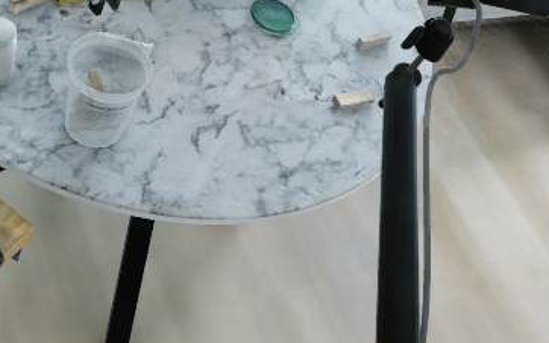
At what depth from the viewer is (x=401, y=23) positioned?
153.9 centimetres

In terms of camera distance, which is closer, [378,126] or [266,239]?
[378,126]

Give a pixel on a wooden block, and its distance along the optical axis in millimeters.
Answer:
(366, 99), 1352 millimeters

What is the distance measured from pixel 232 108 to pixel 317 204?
21.0 centimetres

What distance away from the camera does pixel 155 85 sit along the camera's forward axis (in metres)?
1.227

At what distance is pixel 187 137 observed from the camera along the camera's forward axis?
118.9 cm

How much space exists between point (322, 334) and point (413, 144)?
138.9 centimetres

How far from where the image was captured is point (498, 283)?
2.240 m

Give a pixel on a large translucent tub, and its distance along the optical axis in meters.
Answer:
(126, 78), 1.117 meters

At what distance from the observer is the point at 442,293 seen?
214.9cm

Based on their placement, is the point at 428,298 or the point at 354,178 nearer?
the point at 428,298

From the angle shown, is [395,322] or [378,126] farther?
[378,126]

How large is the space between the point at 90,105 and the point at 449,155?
5.420 feet

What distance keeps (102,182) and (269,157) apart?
27.2cm

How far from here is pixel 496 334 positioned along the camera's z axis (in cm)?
213.2

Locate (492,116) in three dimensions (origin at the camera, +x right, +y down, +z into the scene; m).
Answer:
(0.743, -0.190, 2.662)

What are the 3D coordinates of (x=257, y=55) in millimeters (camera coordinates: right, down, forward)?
(-30, -203, 1346)

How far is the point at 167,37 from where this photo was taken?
1298 millimetres

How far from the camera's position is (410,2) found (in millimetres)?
1592
